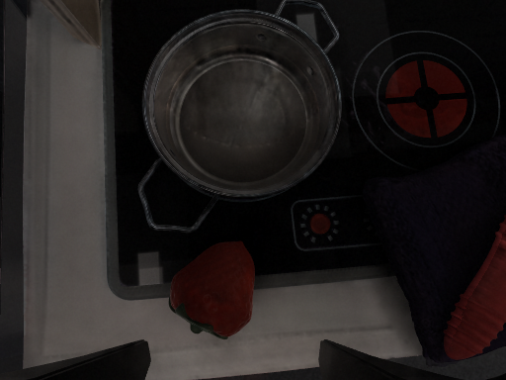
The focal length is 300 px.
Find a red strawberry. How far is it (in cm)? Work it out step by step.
Position in the image: (222, 267)
Opposite edges: (185, 319), (253, 265)
Apparent span = sqrt((253 - 185)**2 + (319 - 265)**2) = 87 px
Actual span ~ 3.9 cm
Depth = focal length * actual span / apparent span = 300 * 3.9 / 87 = 13.4 cm
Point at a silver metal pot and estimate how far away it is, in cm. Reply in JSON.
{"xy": [265, 75], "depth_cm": 18.3}
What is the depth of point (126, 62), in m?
0.18
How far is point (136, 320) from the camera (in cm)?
16.8
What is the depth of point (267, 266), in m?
0.17
